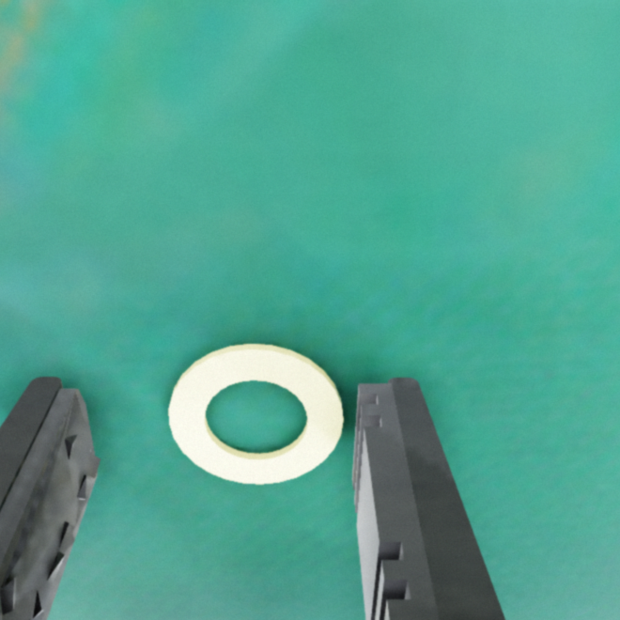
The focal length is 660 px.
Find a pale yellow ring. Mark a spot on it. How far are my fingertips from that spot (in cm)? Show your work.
Where the fingertips would meet: at (228, 430), depth ≈ 8.4 cm
Pale yellow ring: at (311, 450), depth ≈ 9.2 cm
Forward = object depth - fingertip depth = 9.2 - 8.4 = 0.8 cm
Right of the fingertips ≈ 1.1 cm
Down from the fingertips ≈ 0.4 cm
Total distance = sqrt(forward^2 + right^2 + down^2) = sqrt(0.8^2 + 1.1^2 + 0.4^2) = 1.4 cm
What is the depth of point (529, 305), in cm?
8.1
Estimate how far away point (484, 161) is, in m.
0.071
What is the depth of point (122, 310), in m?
0.081
